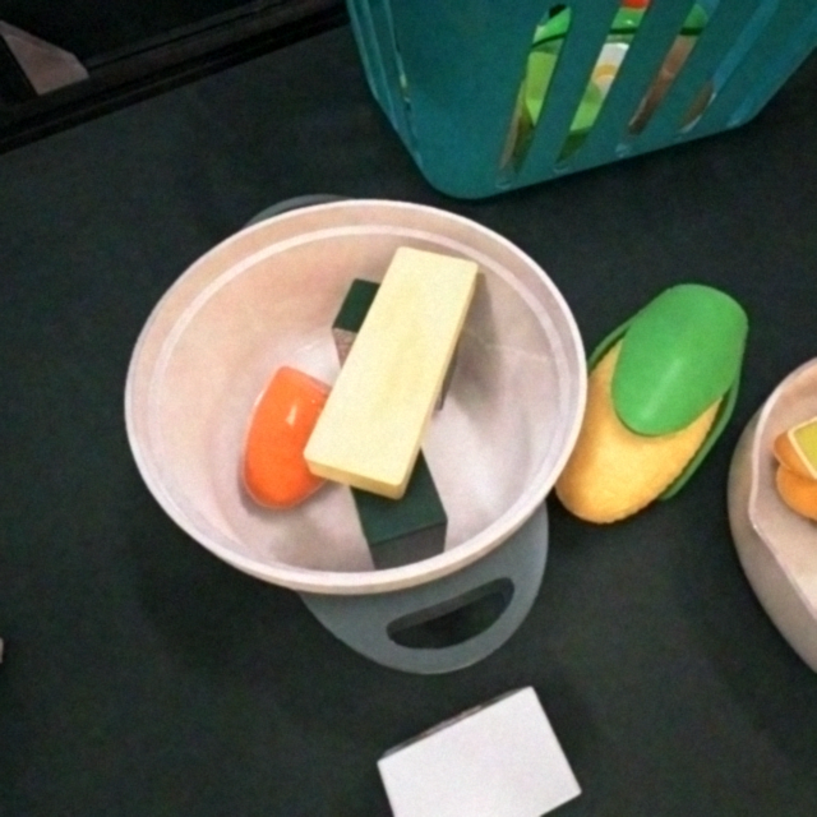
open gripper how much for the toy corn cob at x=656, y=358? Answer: Somewhere near 34 mm.
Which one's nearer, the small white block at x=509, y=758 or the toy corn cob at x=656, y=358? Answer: The small white block, by the look of it.
